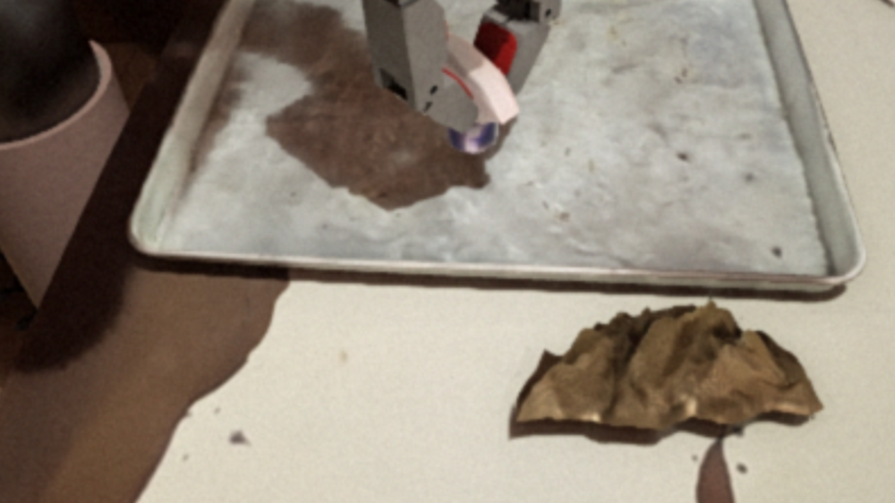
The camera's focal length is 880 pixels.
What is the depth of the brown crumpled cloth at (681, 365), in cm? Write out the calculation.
Real span ≈ 14.5 cm
Edges: (528, 379), (792, 355)
Span in pixels = √((792 - 528)² + (379 - 355)²) = 265 px
Distance from the camera = focal length · real span / span in pixels = 880 · 14.5 / 265 = 48.2 cm
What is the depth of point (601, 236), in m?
0.566
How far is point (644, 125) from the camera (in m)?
0.638
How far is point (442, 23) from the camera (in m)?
0.467
